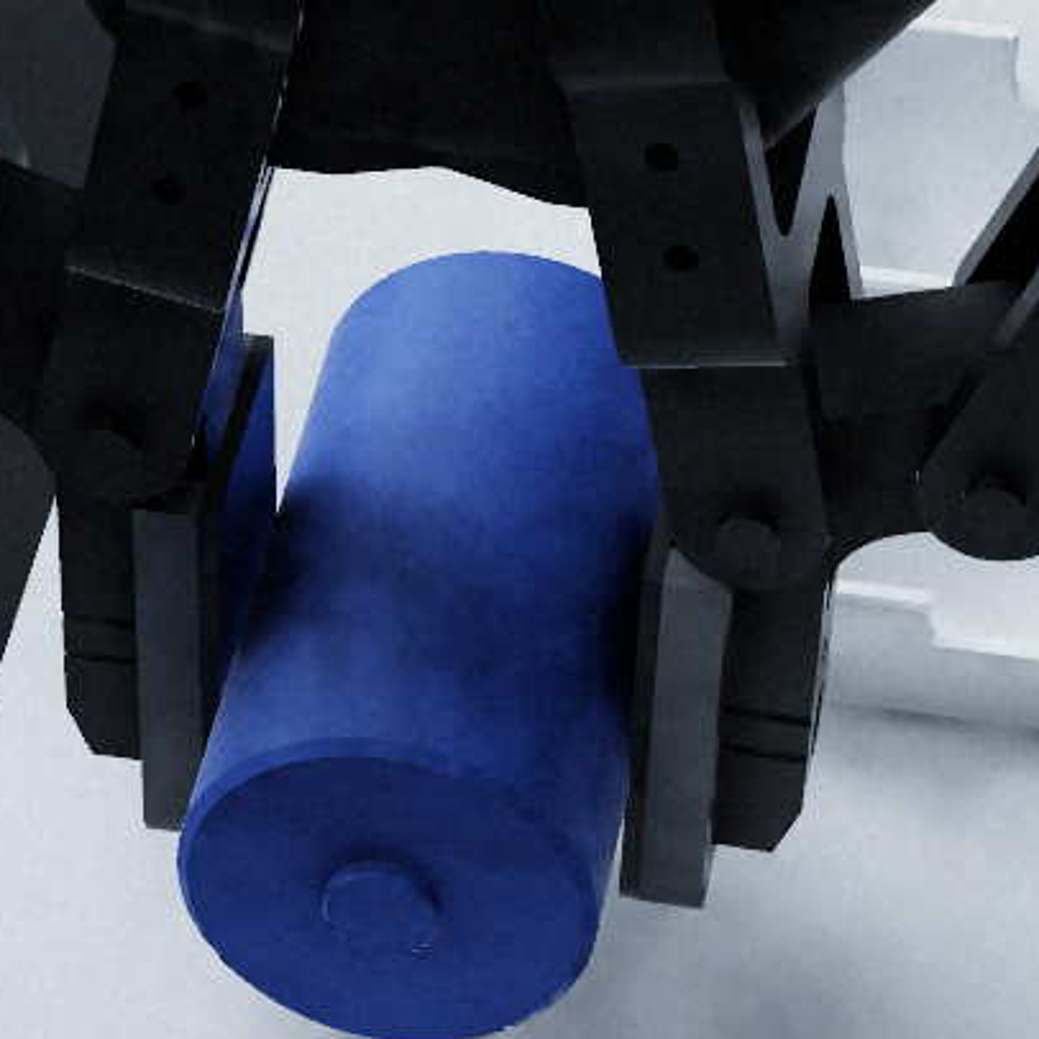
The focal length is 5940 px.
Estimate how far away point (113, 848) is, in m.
0.507
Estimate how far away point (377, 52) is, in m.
0.420
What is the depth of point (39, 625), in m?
0.526
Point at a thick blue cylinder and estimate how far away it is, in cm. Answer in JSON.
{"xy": [438, 710], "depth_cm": 44.6}
